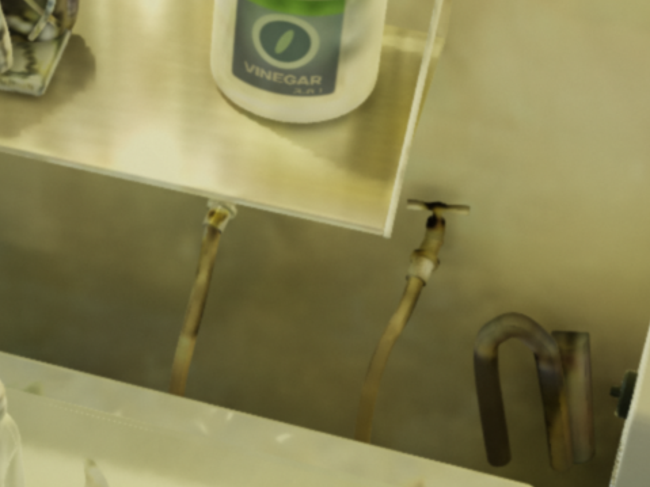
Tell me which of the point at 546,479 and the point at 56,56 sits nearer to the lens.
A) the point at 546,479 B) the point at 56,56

B)

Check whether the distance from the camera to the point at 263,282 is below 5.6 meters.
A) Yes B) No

A)

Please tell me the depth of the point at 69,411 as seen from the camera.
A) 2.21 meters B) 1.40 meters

A)

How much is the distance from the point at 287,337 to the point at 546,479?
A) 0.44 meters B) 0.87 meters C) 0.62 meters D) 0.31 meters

D)

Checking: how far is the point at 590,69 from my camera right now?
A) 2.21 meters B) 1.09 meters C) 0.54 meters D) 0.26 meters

A)

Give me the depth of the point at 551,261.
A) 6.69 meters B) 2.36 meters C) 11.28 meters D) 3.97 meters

B)

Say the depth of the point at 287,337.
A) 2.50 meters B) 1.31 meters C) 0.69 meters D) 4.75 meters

A)

